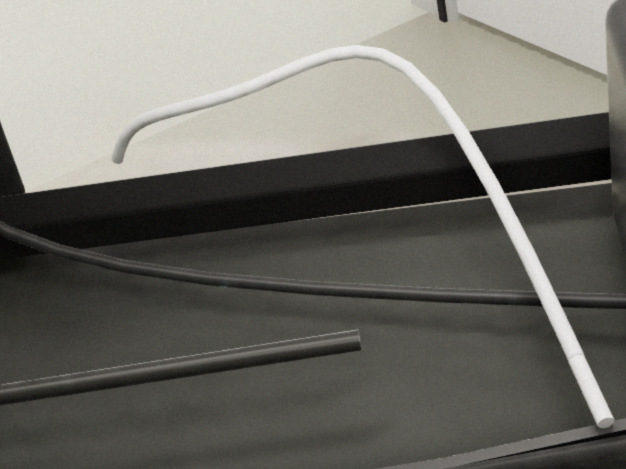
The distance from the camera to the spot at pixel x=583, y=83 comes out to 7 ft.
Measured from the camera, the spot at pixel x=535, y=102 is 7 ft away.
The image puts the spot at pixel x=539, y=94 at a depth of 7 ft.
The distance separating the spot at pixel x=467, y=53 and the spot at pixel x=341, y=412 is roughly 6 ft.
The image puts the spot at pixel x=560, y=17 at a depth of 7 ft.
